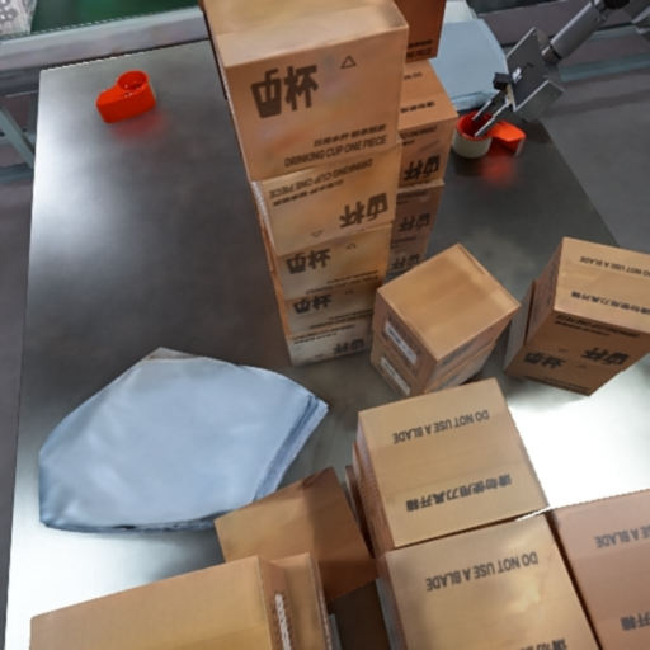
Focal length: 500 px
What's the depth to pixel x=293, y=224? The depth is 21 in.
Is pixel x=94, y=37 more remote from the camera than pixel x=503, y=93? Yep.
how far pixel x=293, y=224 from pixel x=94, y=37 Roughly 48 in.
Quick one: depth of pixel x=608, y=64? Roughly 73 in from the viewpoint.
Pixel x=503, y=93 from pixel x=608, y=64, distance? Around 48 in, point to point.
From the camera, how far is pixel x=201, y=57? Estimated at 53 in.
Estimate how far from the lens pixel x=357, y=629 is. 28 in.
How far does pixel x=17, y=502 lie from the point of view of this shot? Pixel x=17, y=502 sits about 32 in away.
